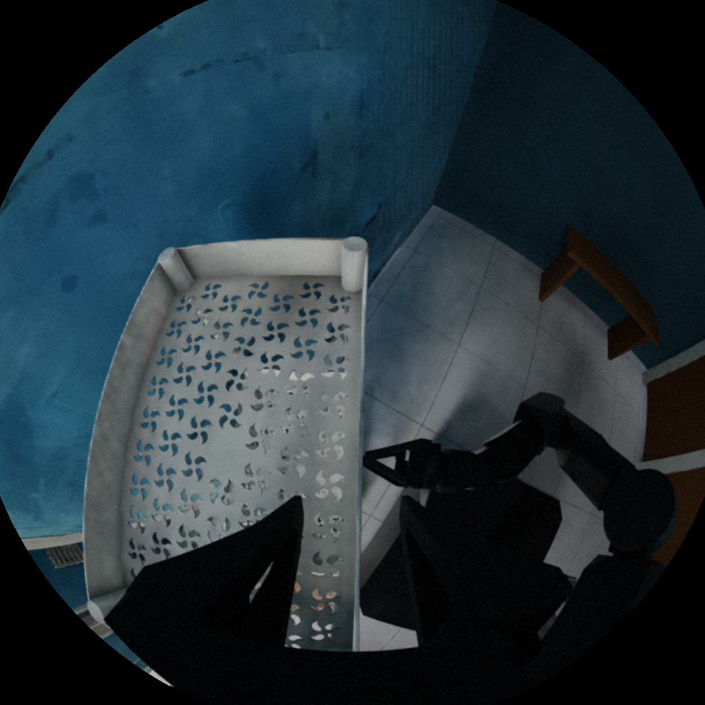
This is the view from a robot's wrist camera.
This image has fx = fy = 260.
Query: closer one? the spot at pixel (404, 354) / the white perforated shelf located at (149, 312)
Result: the white perforated shelf located at (149, 312)
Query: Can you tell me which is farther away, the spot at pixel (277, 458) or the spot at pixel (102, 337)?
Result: the spot at pixel (102, 337)
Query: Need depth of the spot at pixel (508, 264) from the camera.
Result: 52.8in
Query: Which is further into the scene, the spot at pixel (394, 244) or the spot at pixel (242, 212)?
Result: the spot at pixel (394, 244)
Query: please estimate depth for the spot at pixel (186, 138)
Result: 6.1in
